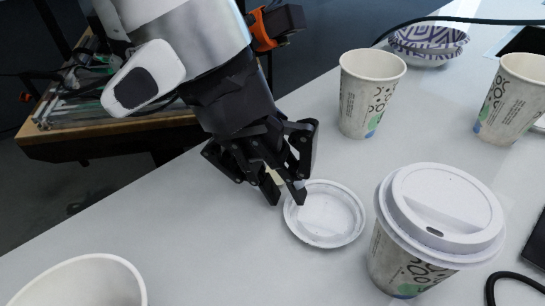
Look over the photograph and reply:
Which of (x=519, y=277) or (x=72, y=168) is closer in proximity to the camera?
(x=519, y=277)

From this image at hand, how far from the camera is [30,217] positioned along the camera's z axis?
140.1cm

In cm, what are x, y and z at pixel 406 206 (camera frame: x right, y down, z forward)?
(9.7, 3.9, 21.0)

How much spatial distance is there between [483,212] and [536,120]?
298 mm

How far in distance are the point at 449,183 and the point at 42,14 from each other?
1069mm

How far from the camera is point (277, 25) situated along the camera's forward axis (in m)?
0.270

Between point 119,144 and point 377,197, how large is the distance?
68.8cm

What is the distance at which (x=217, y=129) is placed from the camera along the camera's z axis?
0.841 feet

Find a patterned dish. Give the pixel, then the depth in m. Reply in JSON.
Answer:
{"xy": [407, 55], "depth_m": 0.599}

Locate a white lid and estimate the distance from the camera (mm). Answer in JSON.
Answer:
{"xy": [325, 203], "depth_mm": 362}

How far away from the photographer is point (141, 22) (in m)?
0.195

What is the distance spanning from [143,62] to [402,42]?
0.545 metres

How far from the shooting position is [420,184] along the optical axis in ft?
0.743

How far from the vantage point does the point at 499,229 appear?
195 millimetres

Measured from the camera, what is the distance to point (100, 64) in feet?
2.917

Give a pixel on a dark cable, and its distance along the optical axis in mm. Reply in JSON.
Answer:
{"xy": [493, 22], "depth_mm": 482}

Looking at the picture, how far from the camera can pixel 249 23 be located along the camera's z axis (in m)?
0.248

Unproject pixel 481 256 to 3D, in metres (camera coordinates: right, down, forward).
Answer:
(0.139, 0.069, 0.193)

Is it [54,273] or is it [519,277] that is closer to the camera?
[54,273]

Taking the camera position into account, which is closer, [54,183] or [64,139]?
[64,139]
